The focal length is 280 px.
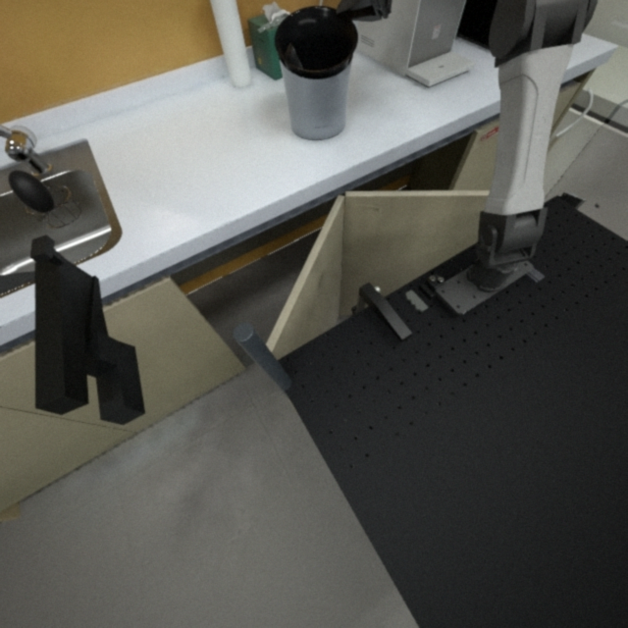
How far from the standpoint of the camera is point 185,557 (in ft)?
3.271

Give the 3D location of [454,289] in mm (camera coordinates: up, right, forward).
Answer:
(46, 271, 547)

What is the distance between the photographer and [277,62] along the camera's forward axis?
0.837 meters

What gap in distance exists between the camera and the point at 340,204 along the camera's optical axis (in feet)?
2.376

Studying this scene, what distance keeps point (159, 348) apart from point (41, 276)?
0.509 metres

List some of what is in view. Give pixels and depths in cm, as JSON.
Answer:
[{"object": "grey bin", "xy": [321, 106], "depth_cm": 63.8}, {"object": "white paper towel roll", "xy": [234, 48], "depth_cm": 78.1}, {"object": "black oval utensil", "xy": [23, 190], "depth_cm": 62.8}, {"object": "cupboard door", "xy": [25, 447], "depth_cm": 80.8}]

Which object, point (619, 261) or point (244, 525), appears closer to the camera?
point (619, 261)

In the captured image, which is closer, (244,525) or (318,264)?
(318,264)

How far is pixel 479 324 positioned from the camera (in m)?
0.537

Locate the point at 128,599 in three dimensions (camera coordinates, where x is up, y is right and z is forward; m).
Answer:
(-0.957, -0.624, 0.953)

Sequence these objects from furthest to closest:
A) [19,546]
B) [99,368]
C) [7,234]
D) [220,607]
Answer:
1. [19,546]
2. [220,607]
3. [7,234]
4. [99,368]

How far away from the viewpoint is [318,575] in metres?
0.956

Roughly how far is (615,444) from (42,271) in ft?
2.683

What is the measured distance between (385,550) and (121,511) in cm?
115.6

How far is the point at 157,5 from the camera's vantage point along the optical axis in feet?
2.377

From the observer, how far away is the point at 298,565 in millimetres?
971

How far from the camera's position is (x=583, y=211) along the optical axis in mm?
1185

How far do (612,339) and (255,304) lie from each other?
4.233 ft
